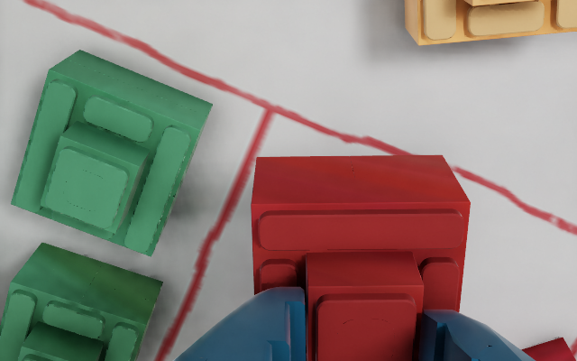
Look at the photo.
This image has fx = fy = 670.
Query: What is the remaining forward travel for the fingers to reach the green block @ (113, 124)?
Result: 43 mm
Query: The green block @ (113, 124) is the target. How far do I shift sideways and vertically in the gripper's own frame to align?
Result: left 40 mm, up 17 mm
